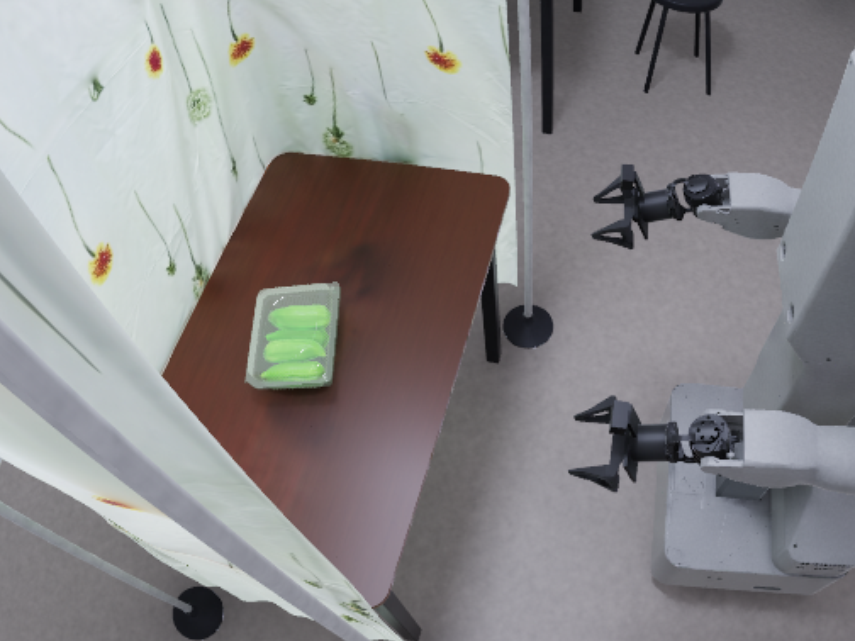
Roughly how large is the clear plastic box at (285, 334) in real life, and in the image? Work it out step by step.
True size ~ 16.5 cm
Endpoints: (251, 331), (335, 339)
Apparent size = sqrt((335 - 251)**2 + (339 - 331)**2) = 84 px
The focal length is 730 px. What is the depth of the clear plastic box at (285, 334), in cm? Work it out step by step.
Depth = focal length * true size / apparent size = 730 * 16.5 / 84 = 143.4 cm
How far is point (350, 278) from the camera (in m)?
1.53
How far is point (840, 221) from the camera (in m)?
0.79
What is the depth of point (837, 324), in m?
0.94
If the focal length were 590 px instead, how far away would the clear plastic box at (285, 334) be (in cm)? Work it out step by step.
Depth = focal length * true size / apparent size = 590 * 16.5 / 84 = 115.9 cm
